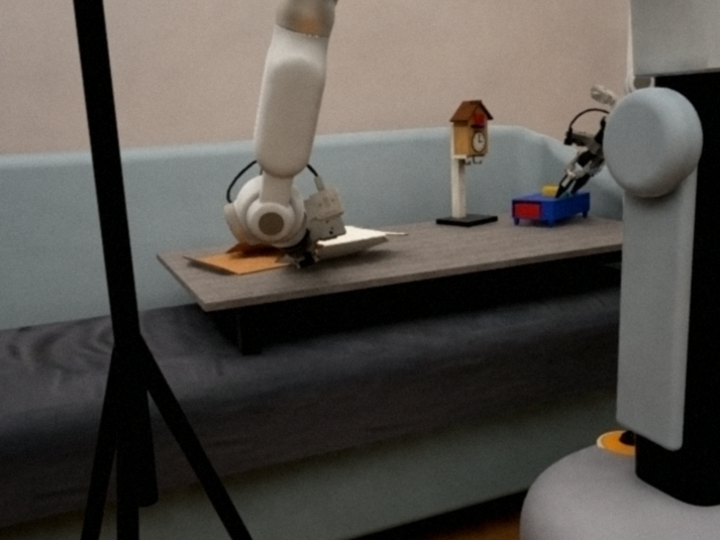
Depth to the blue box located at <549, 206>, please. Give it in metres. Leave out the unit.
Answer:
1.61
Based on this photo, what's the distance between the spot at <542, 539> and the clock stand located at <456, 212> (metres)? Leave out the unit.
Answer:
0.88
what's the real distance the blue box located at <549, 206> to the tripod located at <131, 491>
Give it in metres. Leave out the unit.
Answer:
1.14
